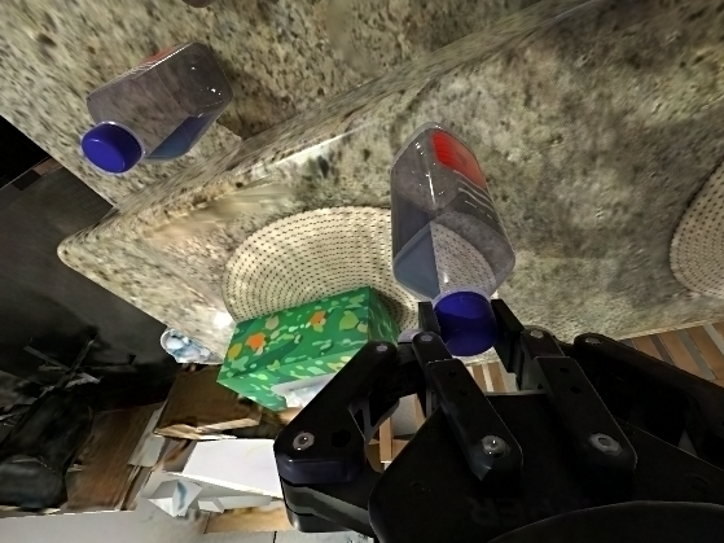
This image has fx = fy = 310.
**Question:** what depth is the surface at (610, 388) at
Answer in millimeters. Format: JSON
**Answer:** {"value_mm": 112}

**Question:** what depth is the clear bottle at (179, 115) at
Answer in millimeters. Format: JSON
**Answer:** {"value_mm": 281}

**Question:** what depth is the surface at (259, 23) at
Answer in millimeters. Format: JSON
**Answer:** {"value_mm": 331}

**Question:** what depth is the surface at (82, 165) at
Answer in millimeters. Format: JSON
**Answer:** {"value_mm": 459}

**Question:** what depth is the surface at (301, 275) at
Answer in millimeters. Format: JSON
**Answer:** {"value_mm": 411}

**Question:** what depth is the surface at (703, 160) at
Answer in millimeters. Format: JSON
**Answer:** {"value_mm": 272}

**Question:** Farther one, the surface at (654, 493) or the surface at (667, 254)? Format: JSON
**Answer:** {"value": "surface at (667, 254)"}

